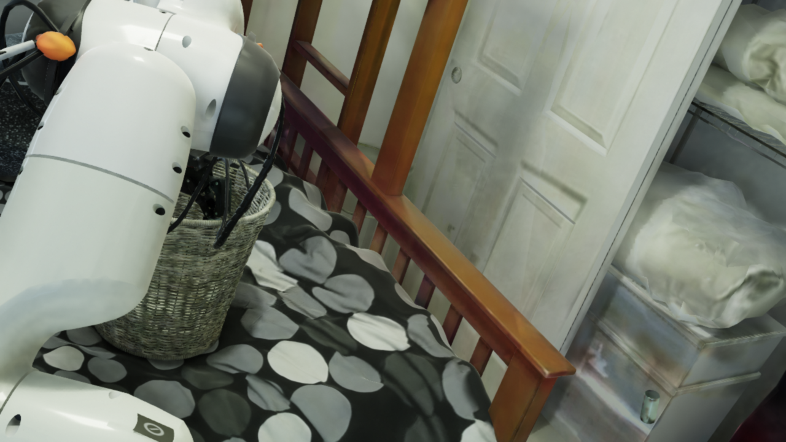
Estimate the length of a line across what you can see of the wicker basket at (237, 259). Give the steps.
Real size ≈ 33.3 cm
Opposite edges: (137, 355), (273, 186)
Size in pixels = √((273 − 137)² + (355 − 186)²) = 217 px
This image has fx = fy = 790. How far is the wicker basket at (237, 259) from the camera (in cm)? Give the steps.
Distance = focal length × real size ÷ size in pixels = 790 × 33.3 ÷ 217 = 121.2 cm
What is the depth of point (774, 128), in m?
2.069
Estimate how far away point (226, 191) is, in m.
1.039
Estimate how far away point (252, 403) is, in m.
1.200
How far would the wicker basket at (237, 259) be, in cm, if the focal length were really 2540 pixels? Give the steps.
Distance = focal length × real size ÷ size in pixels = 2540 × 33.3 ÷ 217 = 389.8 cm
